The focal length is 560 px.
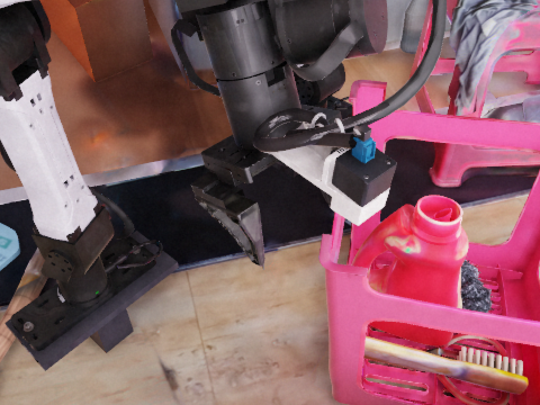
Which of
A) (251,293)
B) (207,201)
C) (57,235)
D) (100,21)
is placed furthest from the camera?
(100,21)

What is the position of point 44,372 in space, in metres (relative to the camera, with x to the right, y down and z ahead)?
(-0.322, 0.243, 0.779)

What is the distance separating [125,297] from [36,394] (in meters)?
0.187

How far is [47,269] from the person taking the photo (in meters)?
0.666

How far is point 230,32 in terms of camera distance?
1.235 ft

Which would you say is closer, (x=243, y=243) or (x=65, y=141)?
(x=243, y=243)

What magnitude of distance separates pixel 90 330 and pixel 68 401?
0.392 feet

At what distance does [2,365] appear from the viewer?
2.587ft

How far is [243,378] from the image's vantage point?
771mm

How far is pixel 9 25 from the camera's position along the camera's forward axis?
0.477m

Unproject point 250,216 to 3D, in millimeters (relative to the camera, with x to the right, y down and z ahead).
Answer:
(-15, 10, 413)

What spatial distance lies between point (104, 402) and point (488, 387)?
503 mm

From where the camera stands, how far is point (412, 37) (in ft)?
4.487

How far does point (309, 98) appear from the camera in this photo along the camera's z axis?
90.4cm

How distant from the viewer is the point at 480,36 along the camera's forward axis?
0.850m

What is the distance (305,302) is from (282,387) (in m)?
0.146

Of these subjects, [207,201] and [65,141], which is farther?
[65,141]

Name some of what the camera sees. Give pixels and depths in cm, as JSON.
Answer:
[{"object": "grey rag", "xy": [475, 19], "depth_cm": 86.1}, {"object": "red handled scissors", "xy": [450, 388], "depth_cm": 72.7}, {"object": "scrub brush", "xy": [393, 353], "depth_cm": 72.4}]
